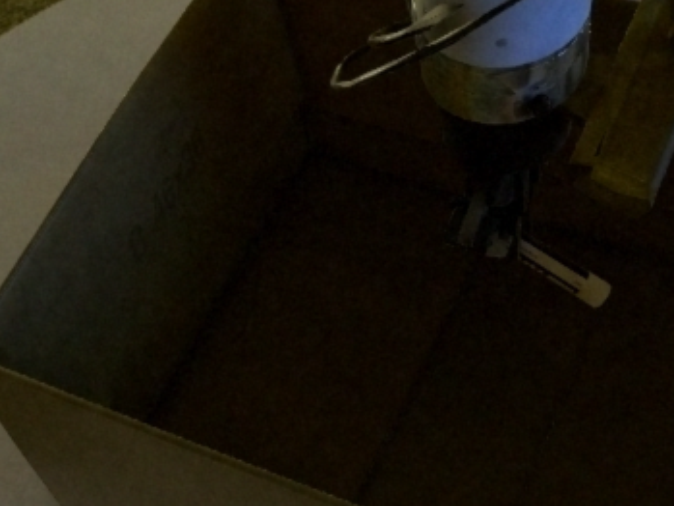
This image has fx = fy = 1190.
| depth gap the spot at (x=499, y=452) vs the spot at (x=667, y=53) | 21.2 cm |
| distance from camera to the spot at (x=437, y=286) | 92.5 cm |
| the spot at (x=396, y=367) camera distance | 89.1 cm |
